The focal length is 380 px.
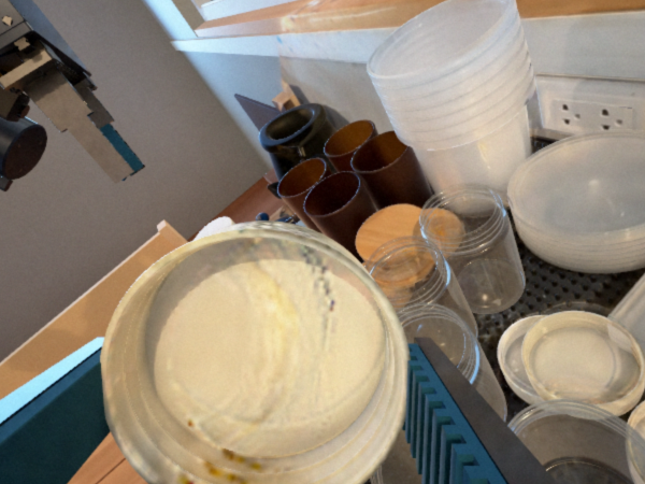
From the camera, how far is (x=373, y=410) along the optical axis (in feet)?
0.30

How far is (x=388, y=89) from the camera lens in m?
0.31

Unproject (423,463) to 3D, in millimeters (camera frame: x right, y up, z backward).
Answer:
(17, -37, -64)

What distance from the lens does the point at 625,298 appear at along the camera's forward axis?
246 mm

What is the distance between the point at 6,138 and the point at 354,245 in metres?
0.40

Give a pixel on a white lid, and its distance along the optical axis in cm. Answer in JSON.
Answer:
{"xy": [274, 399], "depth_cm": 9.5}

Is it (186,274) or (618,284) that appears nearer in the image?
(186,274)

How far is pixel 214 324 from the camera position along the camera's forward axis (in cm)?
9.2

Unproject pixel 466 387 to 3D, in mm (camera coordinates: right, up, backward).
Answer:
(24, -24, -64)

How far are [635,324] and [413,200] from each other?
0.23 meters

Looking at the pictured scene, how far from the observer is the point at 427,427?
62 millimetres

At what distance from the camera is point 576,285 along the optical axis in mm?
309

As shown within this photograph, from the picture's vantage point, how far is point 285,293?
0.300 ft

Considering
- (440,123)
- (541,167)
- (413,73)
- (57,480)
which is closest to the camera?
(57,480)

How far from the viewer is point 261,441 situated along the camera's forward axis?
0.10 meters

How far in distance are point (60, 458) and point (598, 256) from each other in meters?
0.33

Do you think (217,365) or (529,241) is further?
(529,241)

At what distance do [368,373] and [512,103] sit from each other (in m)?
0.29
